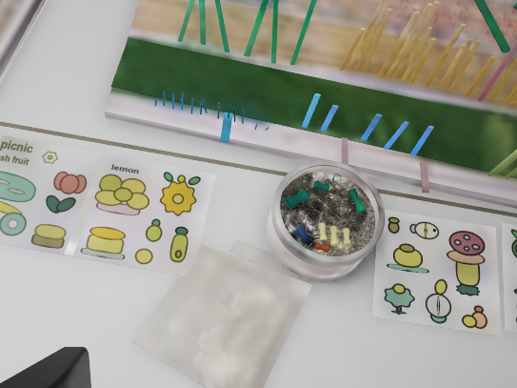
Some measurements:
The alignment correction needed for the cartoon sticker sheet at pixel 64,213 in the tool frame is 112 millimetres to the left and 43 millimetres down.
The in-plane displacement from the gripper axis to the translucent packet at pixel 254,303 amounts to 4 millimetres to the left and 85 millimetres down.
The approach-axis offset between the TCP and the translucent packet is 217 millimetres.
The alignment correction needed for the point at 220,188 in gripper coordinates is 23 millimetres to the left and 33 millimetres down.
